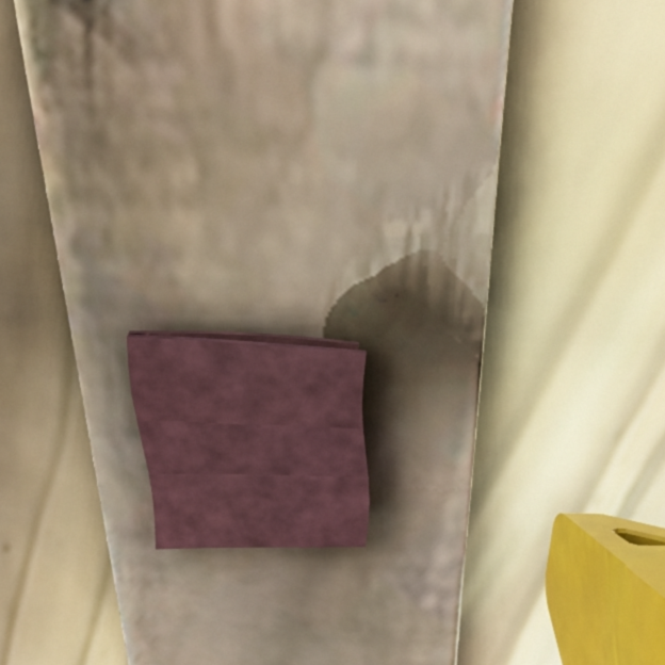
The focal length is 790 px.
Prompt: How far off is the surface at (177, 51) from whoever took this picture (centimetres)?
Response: 11.1

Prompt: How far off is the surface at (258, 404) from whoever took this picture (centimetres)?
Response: 12.8

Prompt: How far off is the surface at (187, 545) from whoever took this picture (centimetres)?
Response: 14.2

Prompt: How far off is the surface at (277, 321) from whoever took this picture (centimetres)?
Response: 13.0

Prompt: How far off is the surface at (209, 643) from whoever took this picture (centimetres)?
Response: 16.2

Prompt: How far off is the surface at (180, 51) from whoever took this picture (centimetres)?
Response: 11.1

